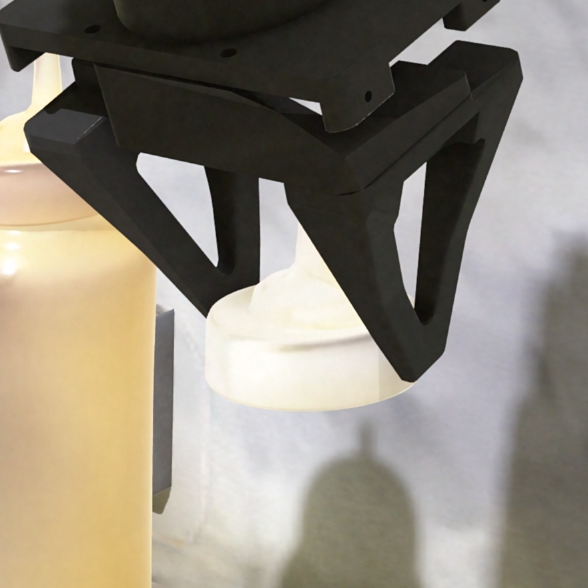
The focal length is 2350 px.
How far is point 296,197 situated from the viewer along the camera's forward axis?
506 millimetres

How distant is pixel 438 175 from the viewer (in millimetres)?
548

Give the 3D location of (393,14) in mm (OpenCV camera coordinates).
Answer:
(21, -60, 500)

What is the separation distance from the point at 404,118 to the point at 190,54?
48mm

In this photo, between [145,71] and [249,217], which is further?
[249,217]

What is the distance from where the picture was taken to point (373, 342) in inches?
21.90

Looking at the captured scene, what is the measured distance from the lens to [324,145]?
1.622 ft

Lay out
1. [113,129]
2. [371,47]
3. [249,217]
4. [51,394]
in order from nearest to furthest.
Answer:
[371,47] < [113,129] < [249,217] < [51,394]

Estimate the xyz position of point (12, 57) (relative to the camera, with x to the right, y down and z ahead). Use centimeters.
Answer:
(-6.5, -5.5, 54.3)

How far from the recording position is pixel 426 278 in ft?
1.826

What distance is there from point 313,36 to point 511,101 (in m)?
0.061

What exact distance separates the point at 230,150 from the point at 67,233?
0.131 m

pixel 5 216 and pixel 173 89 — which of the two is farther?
pixel 5 216

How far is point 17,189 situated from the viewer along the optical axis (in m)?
0.626

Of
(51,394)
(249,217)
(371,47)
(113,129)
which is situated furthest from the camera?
(51,394)

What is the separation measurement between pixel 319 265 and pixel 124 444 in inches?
4.53

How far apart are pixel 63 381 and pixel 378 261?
14.8cm

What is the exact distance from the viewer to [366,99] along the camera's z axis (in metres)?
0.493

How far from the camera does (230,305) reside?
580 mm

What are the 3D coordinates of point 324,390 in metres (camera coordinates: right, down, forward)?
(0.007, 0.023, 0.554)

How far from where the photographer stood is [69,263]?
63.1cm

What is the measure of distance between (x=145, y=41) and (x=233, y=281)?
0.098 m

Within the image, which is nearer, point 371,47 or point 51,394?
point 371,47
